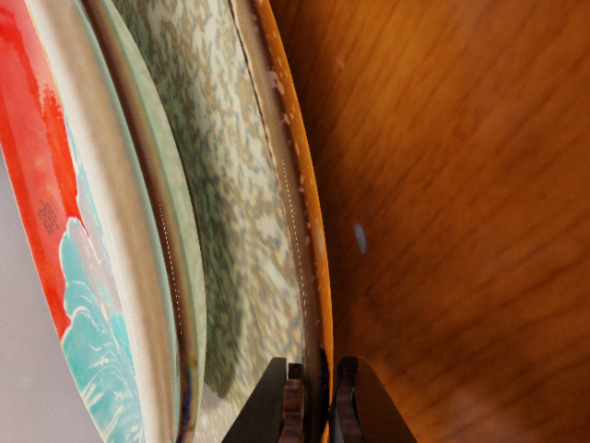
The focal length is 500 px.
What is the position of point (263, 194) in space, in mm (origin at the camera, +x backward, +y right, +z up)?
(-112, -7, 6)

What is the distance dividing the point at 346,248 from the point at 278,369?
3.1 cm

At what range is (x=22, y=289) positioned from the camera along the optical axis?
0.543 meters

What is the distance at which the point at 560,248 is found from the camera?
2.61 inches

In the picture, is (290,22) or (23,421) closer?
(290,22)

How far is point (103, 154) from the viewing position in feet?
0.318

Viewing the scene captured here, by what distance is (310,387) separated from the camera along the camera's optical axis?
0.086 meters

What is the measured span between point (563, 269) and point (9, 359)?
1.828ft

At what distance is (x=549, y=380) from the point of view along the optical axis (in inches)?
2.85

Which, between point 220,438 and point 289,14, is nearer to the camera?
point 289,14

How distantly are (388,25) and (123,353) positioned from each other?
0.180m

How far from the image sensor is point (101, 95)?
104mm

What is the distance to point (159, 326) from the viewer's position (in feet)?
0.361

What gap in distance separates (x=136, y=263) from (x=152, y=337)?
0.017 meters

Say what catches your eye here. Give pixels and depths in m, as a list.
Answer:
- green plate (159, 169): 0.109 m

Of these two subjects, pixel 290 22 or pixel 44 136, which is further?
pixel 44 136

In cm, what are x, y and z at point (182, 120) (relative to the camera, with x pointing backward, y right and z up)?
(-14.5, -3.3, 2.9)

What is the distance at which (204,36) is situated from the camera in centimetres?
11.8
